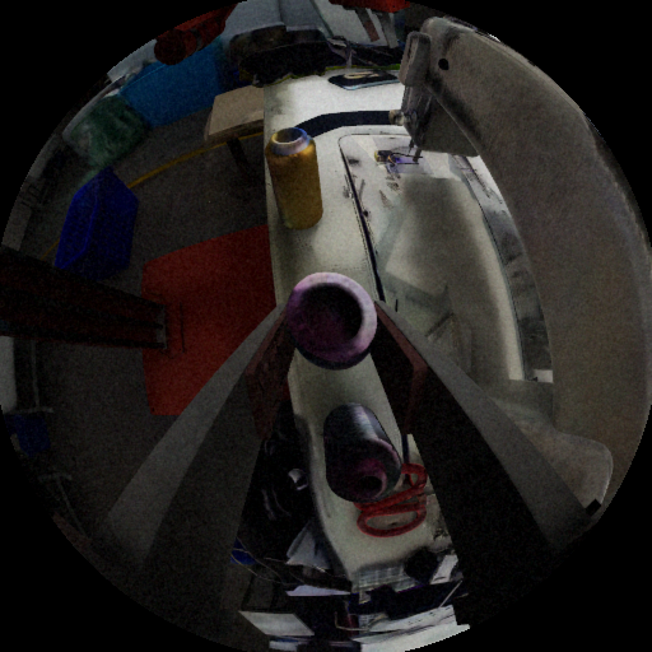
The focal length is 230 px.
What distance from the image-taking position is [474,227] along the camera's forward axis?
0.759ft

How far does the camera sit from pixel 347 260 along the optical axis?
22.8 centimetres

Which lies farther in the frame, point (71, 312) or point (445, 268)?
point (71, 312)

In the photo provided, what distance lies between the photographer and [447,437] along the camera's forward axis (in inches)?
1.25

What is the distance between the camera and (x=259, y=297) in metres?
0.644

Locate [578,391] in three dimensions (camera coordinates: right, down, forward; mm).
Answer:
(123, 32, 60)

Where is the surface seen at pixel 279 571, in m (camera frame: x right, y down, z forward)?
(-0.138, 0.728, 0.396)

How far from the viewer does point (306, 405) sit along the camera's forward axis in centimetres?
21.1

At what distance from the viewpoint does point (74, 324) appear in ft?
0.910

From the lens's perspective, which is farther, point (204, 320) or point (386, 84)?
point (204, 320)

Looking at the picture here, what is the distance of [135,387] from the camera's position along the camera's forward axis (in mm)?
885

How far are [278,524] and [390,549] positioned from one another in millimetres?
249

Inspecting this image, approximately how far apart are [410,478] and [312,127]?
471 mm

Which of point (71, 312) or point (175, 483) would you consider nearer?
point (175, 483)

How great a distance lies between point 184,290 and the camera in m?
0.653

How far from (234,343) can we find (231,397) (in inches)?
25.35

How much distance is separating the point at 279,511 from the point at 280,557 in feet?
0.733
